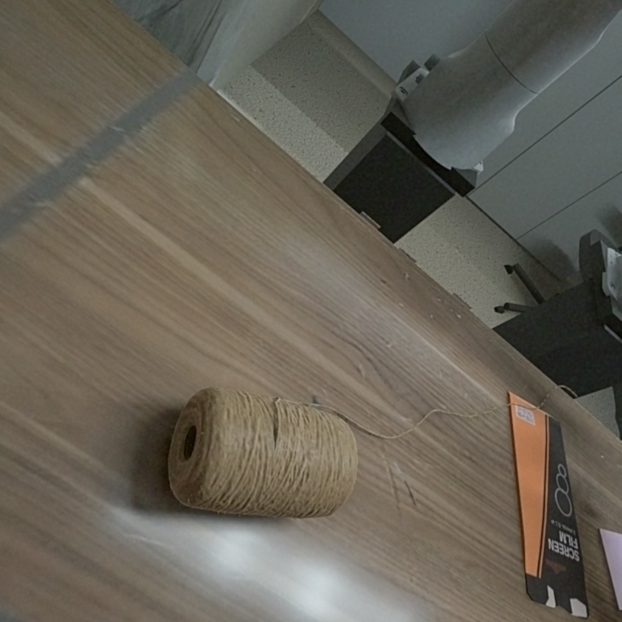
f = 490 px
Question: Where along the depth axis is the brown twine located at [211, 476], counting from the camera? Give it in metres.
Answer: 0.27 m

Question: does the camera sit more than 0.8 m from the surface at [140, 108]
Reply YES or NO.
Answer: NO

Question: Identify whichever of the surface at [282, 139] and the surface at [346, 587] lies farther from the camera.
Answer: the surface at [282, 139]

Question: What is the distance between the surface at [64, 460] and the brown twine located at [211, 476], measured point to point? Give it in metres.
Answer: 0.09 m

